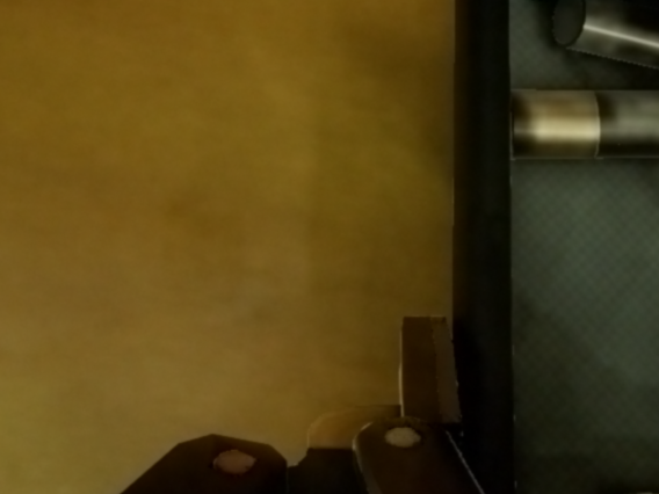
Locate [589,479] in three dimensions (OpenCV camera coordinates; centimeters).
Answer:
(5.1, 4.5, 20.8)

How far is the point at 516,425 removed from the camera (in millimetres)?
208

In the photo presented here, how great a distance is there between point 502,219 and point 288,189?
61mm

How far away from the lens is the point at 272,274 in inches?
8.21

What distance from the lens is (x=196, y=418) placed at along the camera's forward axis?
0.198m

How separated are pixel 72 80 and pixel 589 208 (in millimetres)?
108

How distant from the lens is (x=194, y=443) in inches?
4.77

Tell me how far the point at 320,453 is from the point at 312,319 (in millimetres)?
79

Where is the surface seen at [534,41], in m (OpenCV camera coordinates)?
(0.045, -0.045, 0.233)

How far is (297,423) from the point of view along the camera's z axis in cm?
20.2

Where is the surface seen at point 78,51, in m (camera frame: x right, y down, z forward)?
(-0.049, -0.038, 0.212)

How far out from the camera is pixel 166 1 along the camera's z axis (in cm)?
21.9

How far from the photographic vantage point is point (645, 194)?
22.8 centimetres

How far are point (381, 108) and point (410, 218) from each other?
0.024m

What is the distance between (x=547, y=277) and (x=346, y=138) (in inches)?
1.96

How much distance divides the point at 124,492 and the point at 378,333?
103 millimetres

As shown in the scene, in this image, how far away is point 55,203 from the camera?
20.3 cm

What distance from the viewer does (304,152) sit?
0.217 meters
